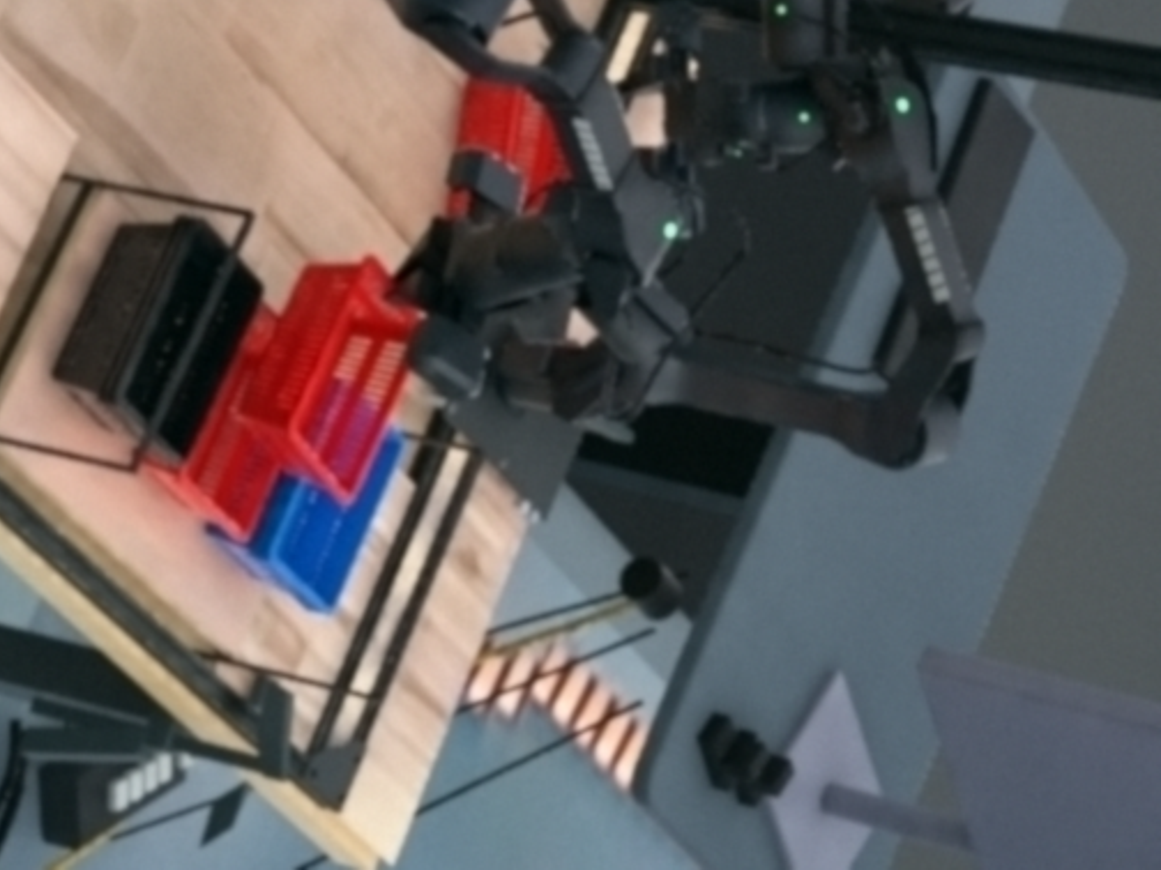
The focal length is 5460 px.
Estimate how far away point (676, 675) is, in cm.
483.9
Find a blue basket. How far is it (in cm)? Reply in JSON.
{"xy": [321, 601], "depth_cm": 416.8}
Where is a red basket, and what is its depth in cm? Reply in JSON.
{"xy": [314, 360], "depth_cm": 397.4}
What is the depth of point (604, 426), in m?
4.609
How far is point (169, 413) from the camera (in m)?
4.005
